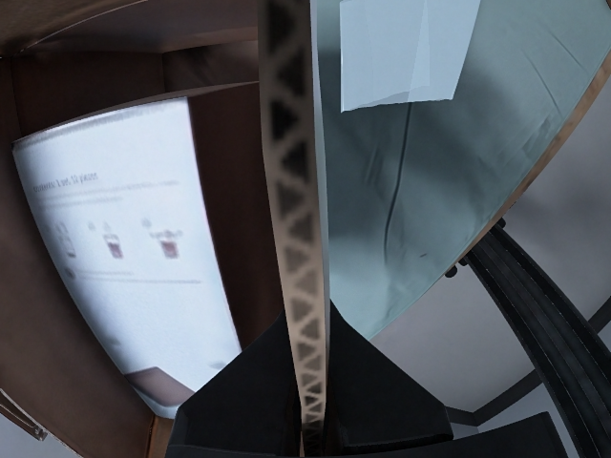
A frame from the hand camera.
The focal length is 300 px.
The depth of the spot at (243, 287) is 0.12 m.
The depth of the spot at (348, 257) is 0.35 m.
The depth of the spot at (206, 164) is 0.08 m.
The depth of the spot at (196, 166) is 0.07 m.
The depth of the spot at (164, 297) is 0.09 m.
The depth of the spot at (217, 365) is 0.11 m.
The direct distance between the spot at (196, 166) and the spot at (217, 365) works out to 0.08 m.
Measured from the camera, the spot at (25, 74) is 0.06 m away.
